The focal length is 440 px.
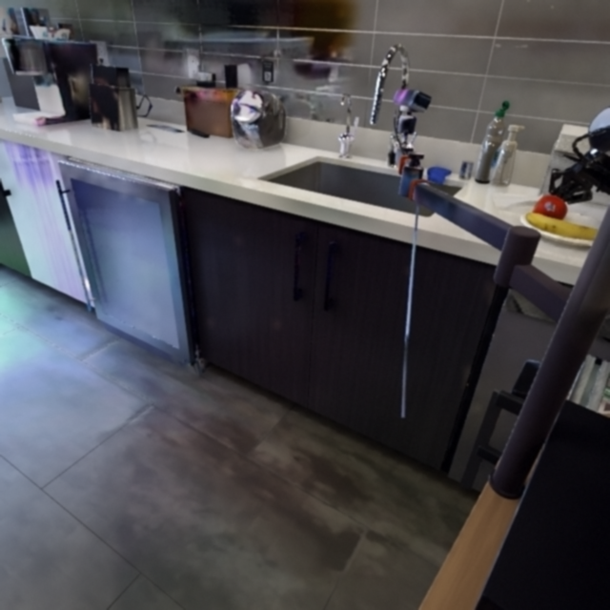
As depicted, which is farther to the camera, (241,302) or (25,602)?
(241,302)

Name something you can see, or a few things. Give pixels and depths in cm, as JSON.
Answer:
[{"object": "cabinet door", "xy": [255, 276], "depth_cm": 146.8}, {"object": "red apple", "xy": [558, 209], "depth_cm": 108.3}, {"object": "cooler door", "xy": [152, 294], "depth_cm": 174.2}]

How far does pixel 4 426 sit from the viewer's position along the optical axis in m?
1.605

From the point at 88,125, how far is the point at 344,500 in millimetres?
1929

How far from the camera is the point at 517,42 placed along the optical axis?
1.312 metres

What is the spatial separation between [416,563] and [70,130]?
2109 mm

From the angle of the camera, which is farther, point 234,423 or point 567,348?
point 234,423

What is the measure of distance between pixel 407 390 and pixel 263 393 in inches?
26.81

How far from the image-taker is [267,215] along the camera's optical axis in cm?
133.1

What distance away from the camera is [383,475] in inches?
58.76

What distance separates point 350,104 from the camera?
1.580m

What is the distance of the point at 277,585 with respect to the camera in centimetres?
118.1

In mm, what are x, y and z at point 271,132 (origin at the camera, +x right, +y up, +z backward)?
(-133, 678, -1726)

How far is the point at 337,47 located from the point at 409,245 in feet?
3.008

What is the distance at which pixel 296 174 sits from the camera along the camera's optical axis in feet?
5.259

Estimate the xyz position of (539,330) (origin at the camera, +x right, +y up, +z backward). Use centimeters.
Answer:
(55.1, -5.9, -103.3)

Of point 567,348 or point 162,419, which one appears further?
point 162,419

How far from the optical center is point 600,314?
401mm
